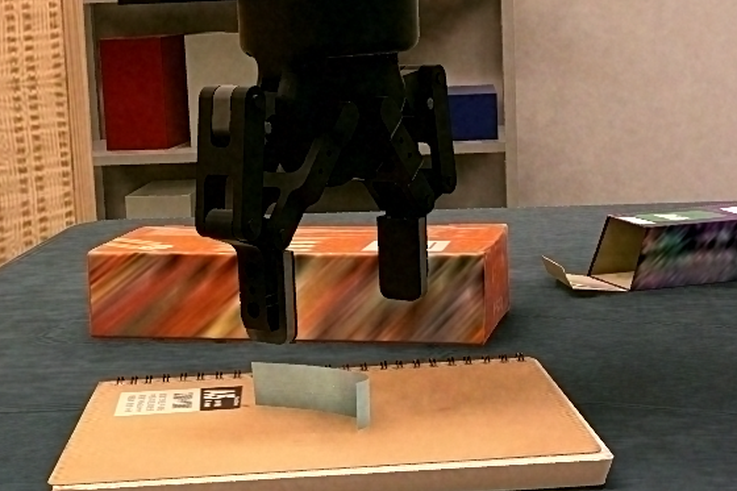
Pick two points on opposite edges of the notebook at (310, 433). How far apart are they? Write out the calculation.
True size ≈ 21.2 cm
Edges: (64, 449), (582, 417)
Apparent size = sqrt((582 - 64)^2 + (449 - 417)^2) = 519 px
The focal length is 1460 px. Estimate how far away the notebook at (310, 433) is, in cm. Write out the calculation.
Distance = focal length * true size / apparent size = 1460 * 21.2 / 519 = 59.6 cm
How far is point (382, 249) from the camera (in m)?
0.664
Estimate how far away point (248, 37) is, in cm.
59.1
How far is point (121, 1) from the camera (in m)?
0.617
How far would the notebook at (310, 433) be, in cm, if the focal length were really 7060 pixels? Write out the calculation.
Distance = focal length * true size / apparent size = 7060 * 21.2 / 519 = 288.4 cm
